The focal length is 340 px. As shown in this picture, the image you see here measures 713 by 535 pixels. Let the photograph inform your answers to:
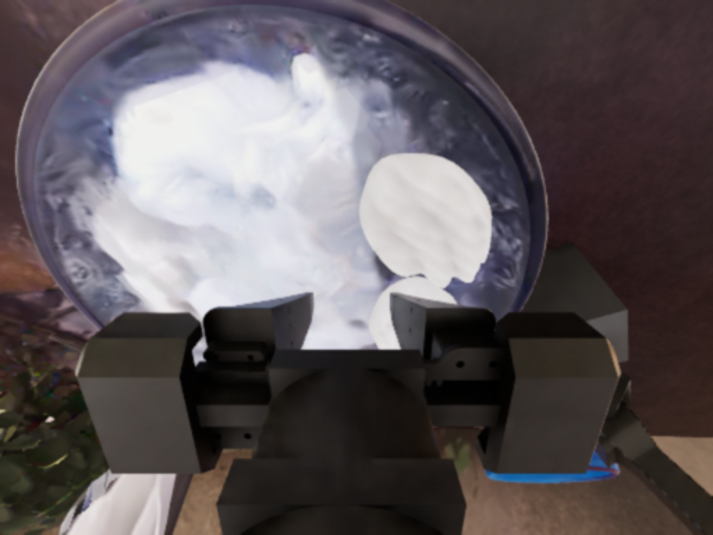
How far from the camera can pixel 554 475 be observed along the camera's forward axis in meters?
0.757

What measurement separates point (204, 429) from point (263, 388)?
27mm

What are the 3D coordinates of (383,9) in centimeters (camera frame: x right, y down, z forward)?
(1.7, -16.0, 20.9)

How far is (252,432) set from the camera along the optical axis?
0.134 m

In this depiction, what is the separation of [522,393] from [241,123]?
25.0 cm

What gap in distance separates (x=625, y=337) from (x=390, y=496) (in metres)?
0.615

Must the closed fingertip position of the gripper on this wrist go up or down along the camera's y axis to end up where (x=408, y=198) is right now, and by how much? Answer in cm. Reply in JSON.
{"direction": "up", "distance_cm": 7.5}

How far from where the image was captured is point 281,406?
0.098 metres

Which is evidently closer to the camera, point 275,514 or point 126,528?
point 275,514

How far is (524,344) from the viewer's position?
11.4 cm

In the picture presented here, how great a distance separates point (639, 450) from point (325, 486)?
0.519 meters

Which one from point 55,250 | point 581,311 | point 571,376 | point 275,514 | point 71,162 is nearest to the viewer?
point 275,514

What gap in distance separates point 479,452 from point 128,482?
29.2 cm

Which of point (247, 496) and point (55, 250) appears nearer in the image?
point (247, 496)

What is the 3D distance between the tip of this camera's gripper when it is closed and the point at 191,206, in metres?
0.183

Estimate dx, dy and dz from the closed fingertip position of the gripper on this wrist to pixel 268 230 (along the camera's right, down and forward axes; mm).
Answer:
(-80, -54, 104)

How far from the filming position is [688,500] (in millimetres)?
363

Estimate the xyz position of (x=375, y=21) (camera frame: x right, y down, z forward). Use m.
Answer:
(0.012, -0.155, 0.213)

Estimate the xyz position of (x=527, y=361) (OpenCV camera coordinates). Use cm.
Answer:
(5.6, 3.1, 11.1)

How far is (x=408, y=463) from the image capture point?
0.073 m

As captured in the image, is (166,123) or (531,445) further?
(166,123)

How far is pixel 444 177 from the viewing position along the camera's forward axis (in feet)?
0.897

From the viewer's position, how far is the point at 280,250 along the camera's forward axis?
1.081 feet

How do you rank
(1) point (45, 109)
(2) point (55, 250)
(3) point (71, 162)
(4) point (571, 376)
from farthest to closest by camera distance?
(2) point (55, 250) > (3) point (71, 162) > (1) point (45, 109) > (4) point (571, 376)

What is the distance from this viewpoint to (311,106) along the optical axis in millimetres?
251

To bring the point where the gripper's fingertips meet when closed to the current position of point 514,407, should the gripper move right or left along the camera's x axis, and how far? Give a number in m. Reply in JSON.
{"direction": "right", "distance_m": 0.056}

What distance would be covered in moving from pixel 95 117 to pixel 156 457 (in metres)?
0.271
